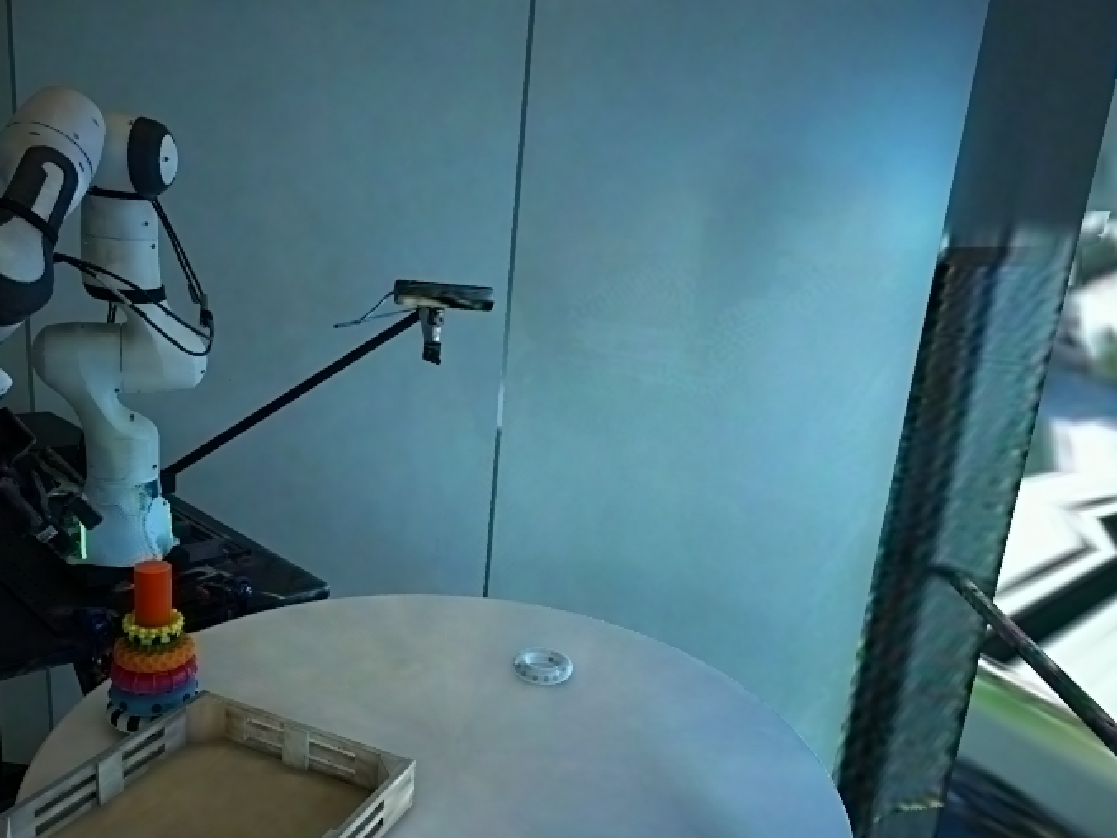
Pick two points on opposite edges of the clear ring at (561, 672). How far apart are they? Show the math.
Real size ~ 8.2 cm
Opposite edges: (513, 665), (572, 665)
Size in pixels = 572 - 513 = 59 px
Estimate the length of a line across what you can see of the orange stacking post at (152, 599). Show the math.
Real size ~ 7.8 cm
Opposite edges: (152, 559), (152, 628)
Size in pixels = 628 - 559 = 69 px
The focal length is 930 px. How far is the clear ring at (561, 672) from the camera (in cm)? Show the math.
Depth = focal length * real size / size in pixels = 930 * 8.2 / 59 = 129.3 cm
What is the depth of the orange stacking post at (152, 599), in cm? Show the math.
Depth = focal length * real size / size in pixels = 930 * 7.8 / 69 = 105.1 cm
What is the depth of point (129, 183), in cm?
129.0
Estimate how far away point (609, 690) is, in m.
1.273
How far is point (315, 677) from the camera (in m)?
1.236
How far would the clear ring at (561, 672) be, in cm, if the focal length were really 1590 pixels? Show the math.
Depth = focal length * real size / size in pixels = 1590 * 8.2 / 59 = 221.0 cm
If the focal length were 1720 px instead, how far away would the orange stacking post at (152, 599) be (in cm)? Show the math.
Depth = focal length * real size / size in pixels = 1720 * 7.8 / 69 = 194.4 cm
